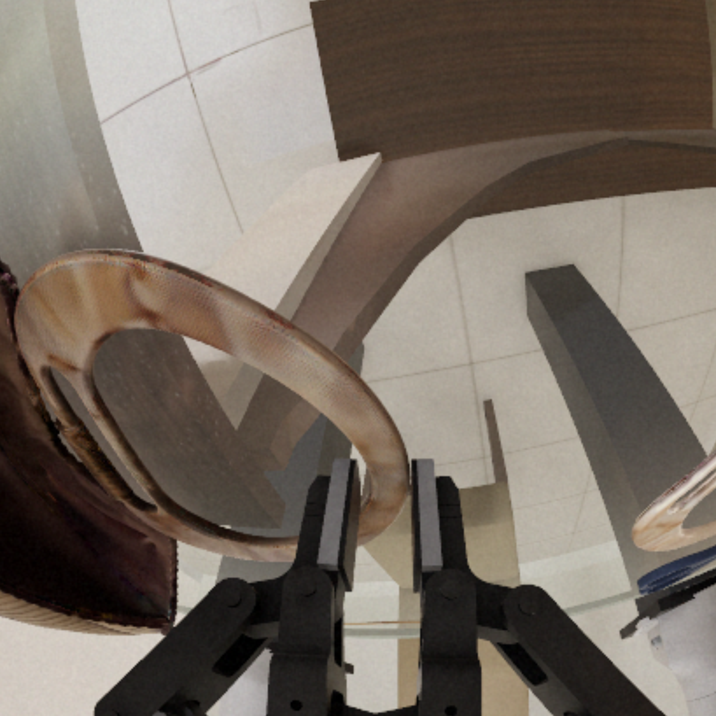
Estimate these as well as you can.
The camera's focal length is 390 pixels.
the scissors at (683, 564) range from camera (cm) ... 21.0
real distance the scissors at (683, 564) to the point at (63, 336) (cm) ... 40.7
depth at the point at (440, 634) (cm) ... 7.1
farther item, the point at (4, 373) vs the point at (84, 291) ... point at (4, 373)
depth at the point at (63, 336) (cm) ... 9.8
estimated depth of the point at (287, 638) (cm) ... 7.3
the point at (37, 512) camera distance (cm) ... 18.9
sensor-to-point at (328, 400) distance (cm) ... 10.0
